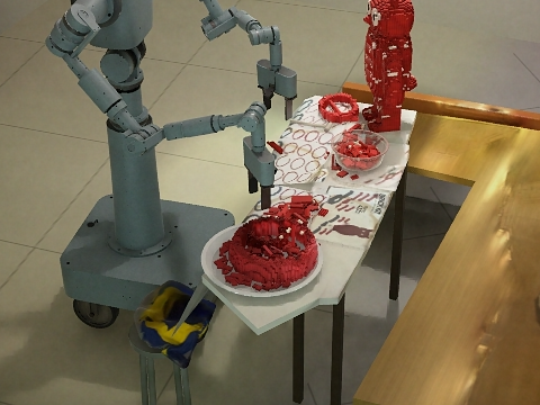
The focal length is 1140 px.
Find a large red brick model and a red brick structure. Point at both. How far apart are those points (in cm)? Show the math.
Large red brick model: pixel (394, 56), depth ~ 373.7 cm
Red brick structure: pixel (250, 233), depth ~ 344.2 cm
Gap across the image ~ 75.2 cm
Depth gap = 373.7 - 344.2 = 29.5 cm
Total distance = sqrt(gap across the image**2 + depth gap**2) = sqrt(75.2**2 + 29.5**2) = 80.8 cm
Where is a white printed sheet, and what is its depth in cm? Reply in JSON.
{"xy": [396, 154], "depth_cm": 383.1}
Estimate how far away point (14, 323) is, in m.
4.44
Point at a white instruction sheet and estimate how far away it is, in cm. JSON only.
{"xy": [357, 224], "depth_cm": 352.2}
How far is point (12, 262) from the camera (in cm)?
475.8
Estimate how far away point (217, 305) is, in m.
4.46
